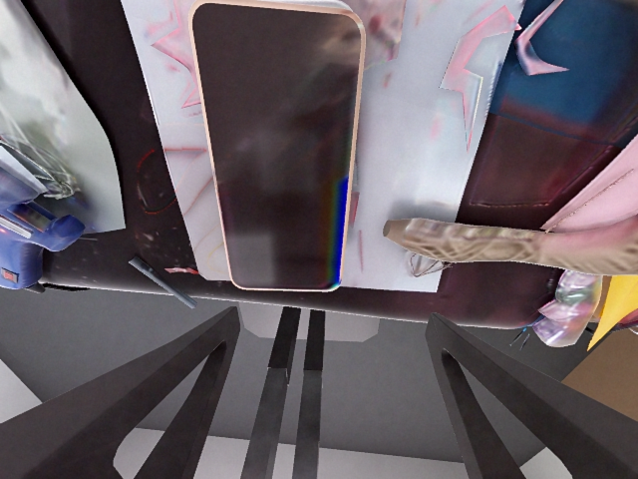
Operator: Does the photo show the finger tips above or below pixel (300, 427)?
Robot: Above
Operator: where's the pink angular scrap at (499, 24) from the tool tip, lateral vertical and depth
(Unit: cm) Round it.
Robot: 8 to the right, 13 up, 8 forward
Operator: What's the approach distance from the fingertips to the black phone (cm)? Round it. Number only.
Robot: 4
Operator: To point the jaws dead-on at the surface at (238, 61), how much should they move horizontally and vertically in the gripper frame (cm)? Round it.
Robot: 4 to the left, 11 up
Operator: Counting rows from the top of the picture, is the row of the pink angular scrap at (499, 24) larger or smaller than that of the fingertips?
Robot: Smaller
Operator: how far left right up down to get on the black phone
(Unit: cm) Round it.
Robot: 3 to the left, 7 up
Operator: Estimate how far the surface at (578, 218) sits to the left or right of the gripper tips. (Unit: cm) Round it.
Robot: 16 to the right
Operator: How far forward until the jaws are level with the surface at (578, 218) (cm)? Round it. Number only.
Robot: 7
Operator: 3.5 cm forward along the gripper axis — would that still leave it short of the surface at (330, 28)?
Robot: Yes
